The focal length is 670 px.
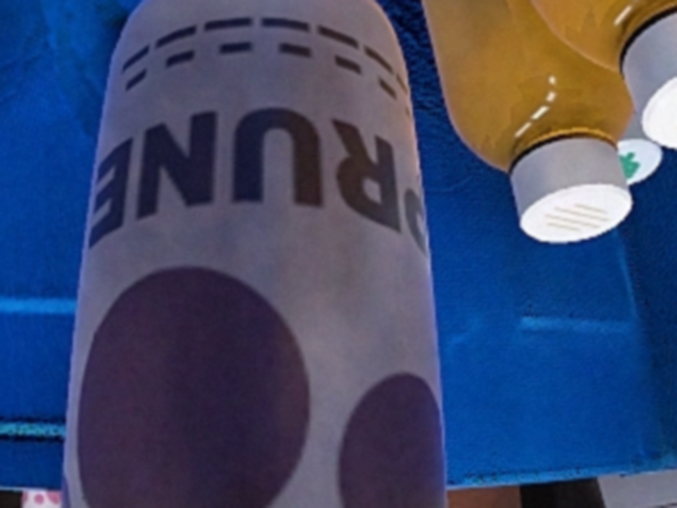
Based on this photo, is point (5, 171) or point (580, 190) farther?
point (5, 171)

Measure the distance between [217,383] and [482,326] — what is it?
230 mm

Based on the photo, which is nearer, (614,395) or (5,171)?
(5,171)

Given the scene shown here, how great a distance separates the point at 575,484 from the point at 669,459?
0.353 feet

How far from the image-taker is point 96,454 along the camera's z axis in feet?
0.28

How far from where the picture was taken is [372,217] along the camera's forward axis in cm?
10.2

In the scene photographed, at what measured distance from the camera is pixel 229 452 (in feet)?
0.26

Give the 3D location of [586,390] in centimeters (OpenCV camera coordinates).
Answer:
(12.1, 6.4, 30.5)

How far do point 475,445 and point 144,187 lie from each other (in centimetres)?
21.9

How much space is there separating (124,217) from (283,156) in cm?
2.6

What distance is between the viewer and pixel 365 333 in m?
0.09

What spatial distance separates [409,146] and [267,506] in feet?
0.23

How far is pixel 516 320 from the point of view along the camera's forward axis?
1.001ft

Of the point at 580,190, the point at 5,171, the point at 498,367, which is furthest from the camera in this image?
the point at 498,367

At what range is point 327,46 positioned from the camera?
112 mm

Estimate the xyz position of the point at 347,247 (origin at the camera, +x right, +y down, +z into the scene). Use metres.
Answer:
(0.001, -0.001, 0.097)

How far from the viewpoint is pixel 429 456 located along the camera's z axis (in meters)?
0.10

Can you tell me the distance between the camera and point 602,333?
319 mm

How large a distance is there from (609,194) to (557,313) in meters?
0.12

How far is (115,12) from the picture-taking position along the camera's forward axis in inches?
11.79

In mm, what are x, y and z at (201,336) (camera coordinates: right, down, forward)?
(-18, 11, 86)

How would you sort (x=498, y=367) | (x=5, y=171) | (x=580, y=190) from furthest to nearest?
1. (x=498, y=367)
2. (x=5, y=171)
3. (x=580, y=190)
